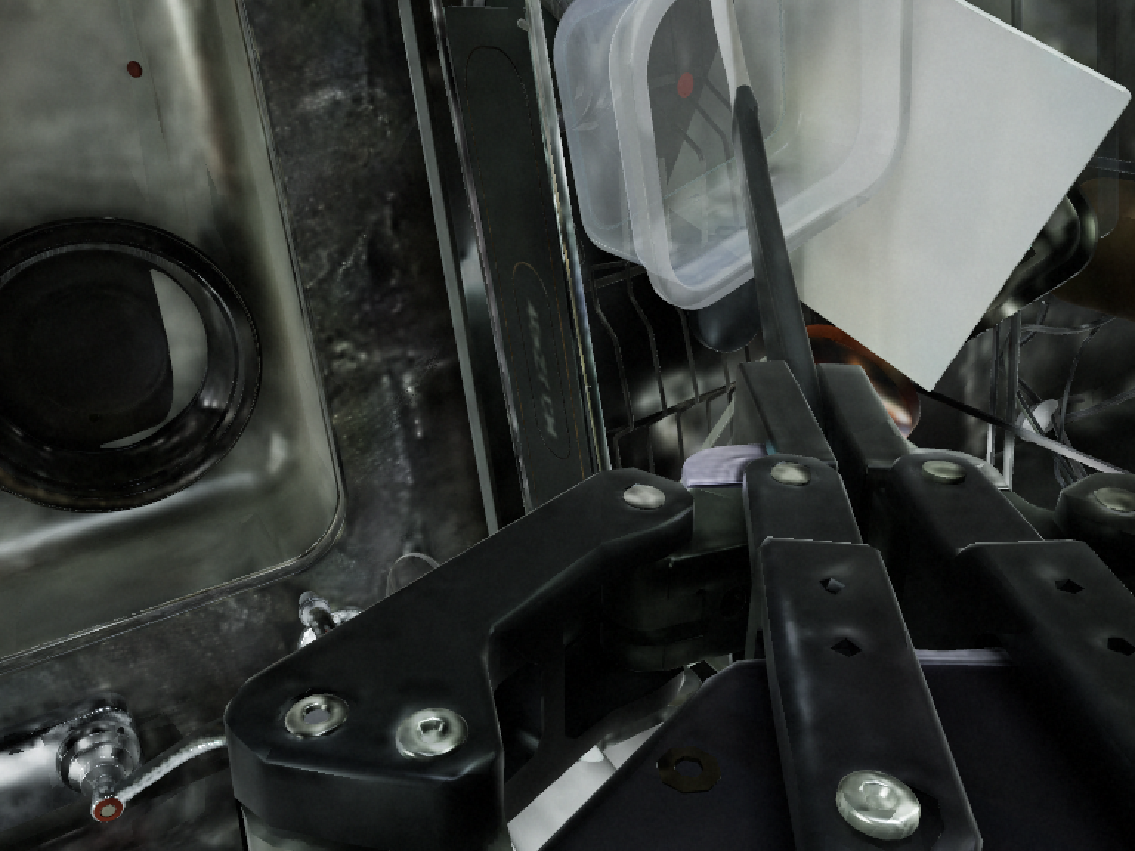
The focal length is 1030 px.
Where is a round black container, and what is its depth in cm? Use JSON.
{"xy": [98, 309], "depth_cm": 64.6}
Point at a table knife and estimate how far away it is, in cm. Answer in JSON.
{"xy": [789, 340], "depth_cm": 16.5}
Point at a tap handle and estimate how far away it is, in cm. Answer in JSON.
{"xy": [117, 794], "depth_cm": 53.7}
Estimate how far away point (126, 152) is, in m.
0.624
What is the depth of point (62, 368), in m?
0.647
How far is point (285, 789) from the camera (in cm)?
8.0
